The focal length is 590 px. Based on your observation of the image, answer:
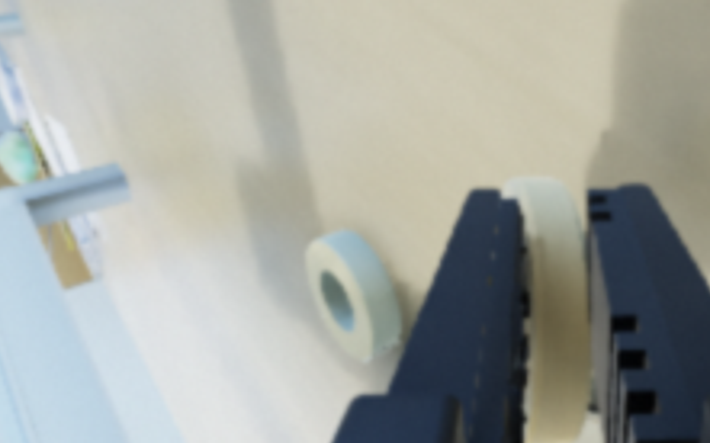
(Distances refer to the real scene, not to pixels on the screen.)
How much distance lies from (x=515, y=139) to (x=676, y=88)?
4.4cm

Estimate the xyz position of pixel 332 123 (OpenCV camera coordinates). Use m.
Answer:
(-0.005, -0.033, 0.208)

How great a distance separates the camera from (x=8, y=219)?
1.919ft

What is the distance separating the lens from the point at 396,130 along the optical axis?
173 millimetres

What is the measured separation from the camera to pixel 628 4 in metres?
0.09

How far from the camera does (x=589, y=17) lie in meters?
0.10

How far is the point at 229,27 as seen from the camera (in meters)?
0.26

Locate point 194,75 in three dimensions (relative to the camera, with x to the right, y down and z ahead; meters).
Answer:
(-0.072, -0.074, 0.328)

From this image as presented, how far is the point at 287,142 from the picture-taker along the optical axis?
25.0cm

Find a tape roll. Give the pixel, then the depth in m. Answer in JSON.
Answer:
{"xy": [358, 280], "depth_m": 0.205}

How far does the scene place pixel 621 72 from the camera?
9.6 cm

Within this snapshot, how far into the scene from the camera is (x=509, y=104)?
0.412 ft

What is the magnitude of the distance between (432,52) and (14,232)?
509 mm

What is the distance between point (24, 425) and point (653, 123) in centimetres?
44.4

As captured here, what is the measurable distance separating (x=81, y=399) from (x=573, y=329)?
441mm
